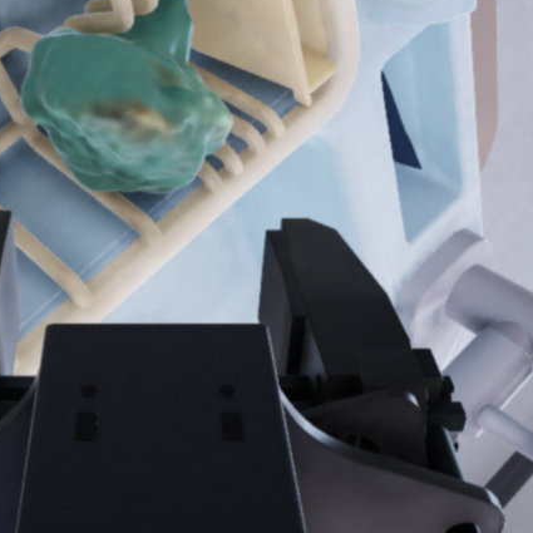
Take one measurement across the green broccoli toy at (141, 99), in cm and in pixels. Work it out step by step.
True span ≈ 4.2 cm
Edges: (47, 134), (201, 78)
Apparent span = √((201 - 47)² + (134 - 78)²) = 164 px
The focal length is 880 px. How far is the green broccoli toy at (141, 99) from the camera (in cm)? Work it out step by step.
Depth = focal length × true span / apparent span = 880 × 4.2 / 164 = 22.5 cm
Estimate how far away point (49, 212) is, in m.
0.252
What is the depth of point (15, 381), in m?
0.147
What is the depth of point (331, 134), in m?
0.278
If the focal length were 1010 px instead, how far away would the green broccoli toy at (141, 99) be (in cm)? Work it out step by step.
Depth = focal length × true span / apparent span = 1010 × 4.2 / 164 = 25.9 cm
